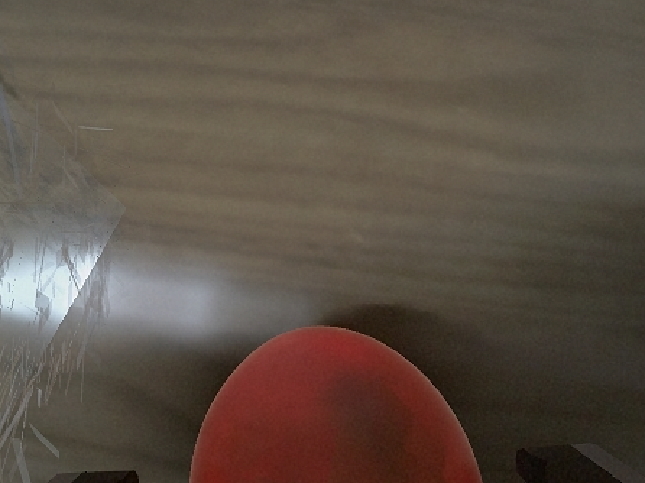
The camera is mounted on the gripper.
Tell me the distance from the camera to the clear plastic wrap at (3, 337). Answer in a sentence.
The clear plastic wrap at (3, 337) sits about 110 millimetres away.
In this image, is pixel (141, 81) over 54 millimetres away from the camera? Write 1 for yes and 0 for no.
1
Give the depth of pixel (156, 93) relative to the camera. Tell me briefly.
114 millimetres, roughly.
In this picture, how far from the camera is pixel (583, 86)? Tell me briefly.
Maybe 118 millimetres.
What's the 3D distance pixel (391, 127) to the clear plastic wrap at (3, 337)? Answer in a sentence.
My estimate is 124 millimetres.
